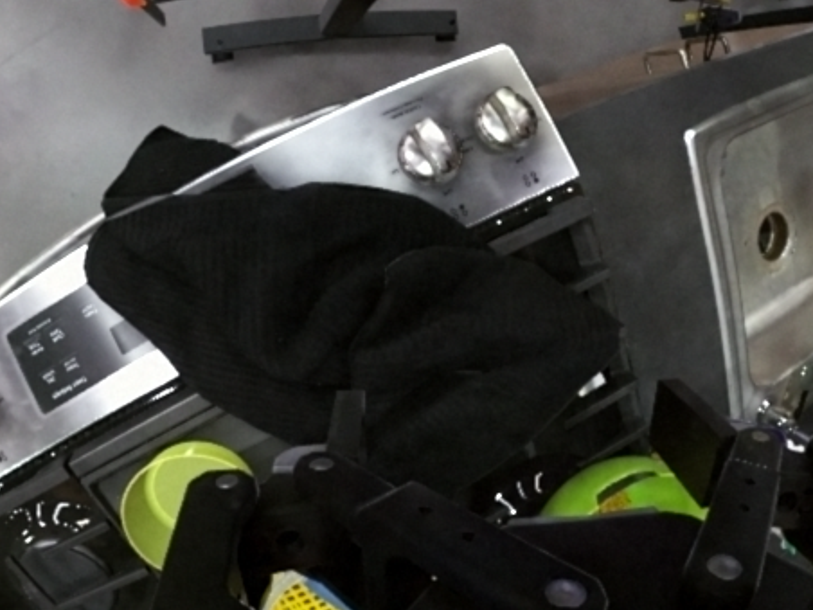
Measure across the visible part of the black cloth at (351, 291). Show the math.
Physical size ≈ 21.3 cm
Endpoints: (278, 438), (401, 192)
Size in the image = √((401 − 278)² + (438 − 192)²) = 275 px
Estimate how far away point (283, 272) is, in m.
0.402
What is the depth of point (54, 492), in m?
0.502
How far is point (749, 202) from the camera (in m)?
0.741
